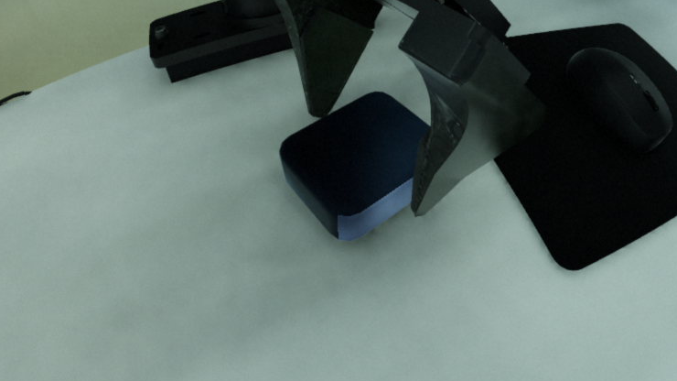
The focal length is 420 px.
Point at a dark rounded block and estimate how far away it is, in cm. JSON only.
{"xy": [361, 160], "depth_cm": 21.3}
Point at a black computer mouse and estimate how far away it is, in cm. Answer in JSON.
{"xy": [638, 128], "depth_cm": 22.1}
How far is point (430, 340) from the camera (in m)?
0.18
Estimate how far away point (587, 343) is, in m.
0.16
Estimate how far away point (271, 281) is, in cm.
20.7
